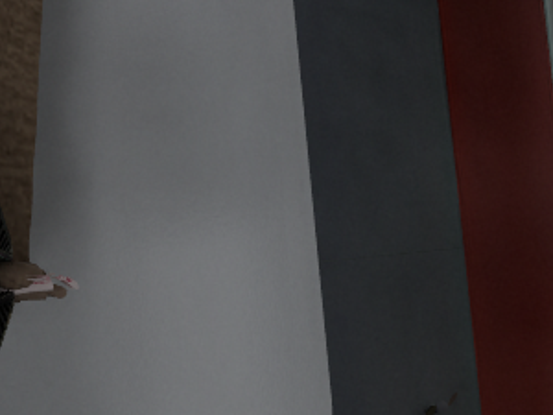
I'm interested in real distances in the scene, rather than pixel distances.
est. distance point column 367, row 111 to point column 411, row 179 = 0.28 m
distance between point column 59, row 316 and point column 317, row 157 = 1.35 m
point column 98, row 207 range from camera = 0.34 m
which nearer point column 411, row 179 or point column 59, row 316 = point column 59, row 316
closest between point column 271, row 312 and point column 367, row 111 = point column 271, row 312
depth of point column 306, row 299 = 0.45 m
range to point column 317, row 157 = 1.63 m
